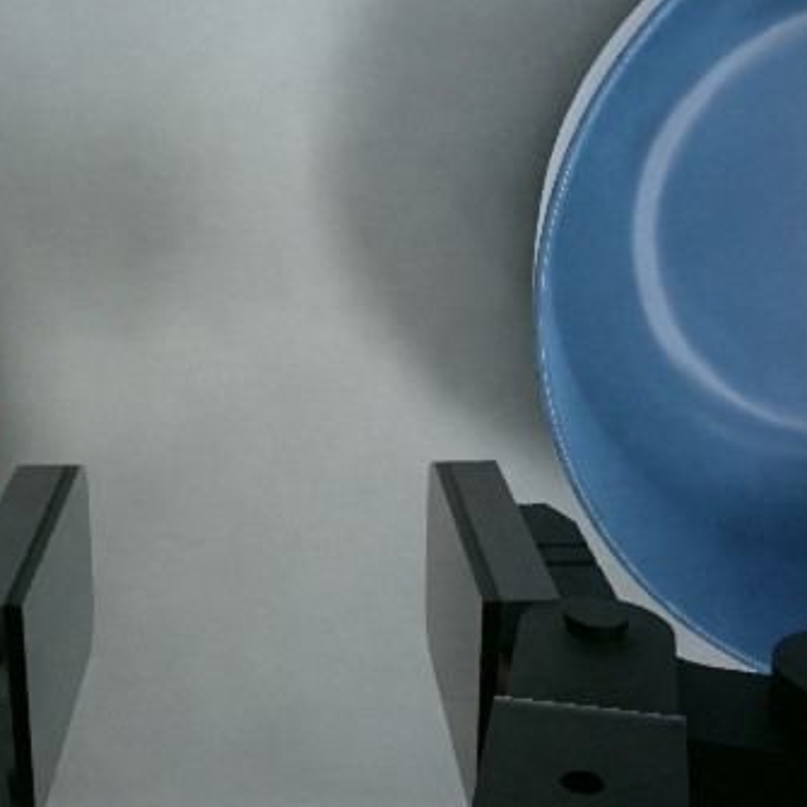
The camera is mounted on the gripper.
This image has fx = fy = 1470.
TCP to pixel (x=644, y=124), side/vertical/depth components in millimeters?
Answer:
right by 60; up by 35; forward by 90
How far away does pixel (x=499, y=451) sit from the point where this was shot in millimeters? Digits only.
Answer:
254
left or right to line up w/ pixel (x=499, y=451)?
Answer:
right
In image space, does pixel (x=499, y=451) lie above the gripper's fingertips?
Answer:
yes
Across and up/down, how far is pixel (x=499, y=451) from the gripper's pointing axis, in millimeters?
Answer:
right by 41; down by 22
